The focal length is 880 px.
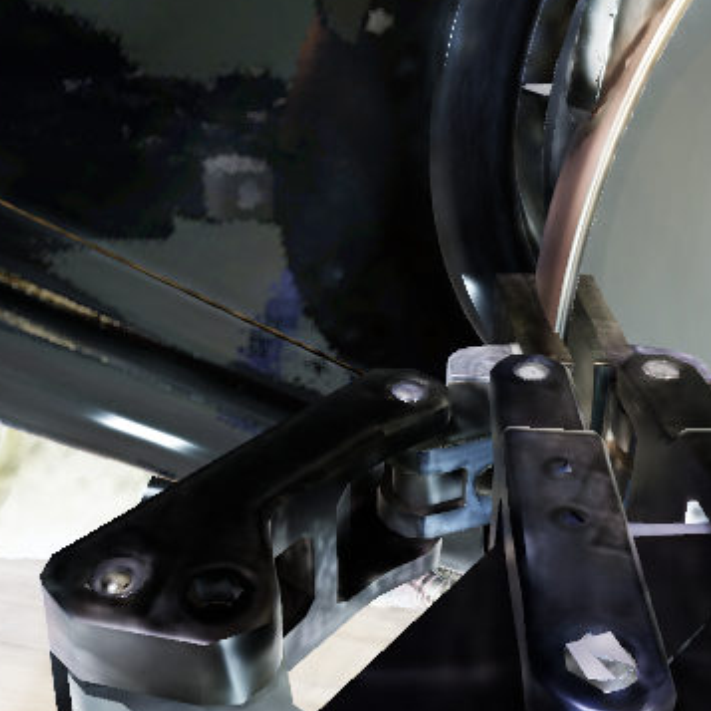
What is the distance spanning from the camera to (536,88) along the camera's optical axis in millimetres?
193

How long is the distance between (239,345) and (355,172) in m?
0.04

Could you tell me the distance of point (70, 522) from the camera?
254mm

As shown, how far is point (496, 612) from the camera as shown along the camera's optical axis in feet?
0.29

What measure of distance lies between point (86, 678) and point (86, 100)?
0.10m

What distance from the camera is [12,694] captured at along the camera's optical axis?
135.9 cm

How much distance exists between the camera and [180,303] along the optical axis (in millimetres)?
180

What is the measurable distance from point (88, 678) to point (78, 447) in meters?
0.10

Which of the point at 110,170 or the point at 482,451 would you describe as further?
the point at 110,170

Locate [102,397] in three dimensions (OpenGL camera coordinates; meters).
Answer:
(-0.049, -0.008, -0.173)

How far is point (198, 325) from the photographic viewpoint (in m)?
0.18

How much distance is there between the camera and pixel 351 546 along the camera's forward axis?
128 millimetres

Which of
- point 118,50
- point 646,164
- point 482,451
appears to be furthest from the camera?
point 646,164

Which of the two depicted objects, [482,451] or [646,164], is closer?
[482,451]

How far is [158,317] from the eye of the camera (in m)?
0.18

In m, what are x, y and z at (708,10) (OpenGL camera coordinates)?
(0.075, 0.073, -0.178)

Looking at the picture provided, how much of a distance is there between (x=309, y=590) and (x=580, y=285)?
7.9 centimetres

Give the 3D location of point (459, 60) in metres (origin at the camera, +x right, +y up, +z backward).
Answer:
(0.022, 0.062, -0.180)

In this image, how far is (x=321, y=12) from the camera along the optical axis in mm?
166

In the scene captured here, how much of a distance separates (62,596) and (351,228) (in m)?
0.12

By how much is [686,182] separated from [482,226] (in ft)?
0.15

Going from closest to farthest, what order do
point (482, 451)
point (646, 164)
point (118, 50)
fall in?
point (482, 451) → point (118, 50) → point (646, 164)
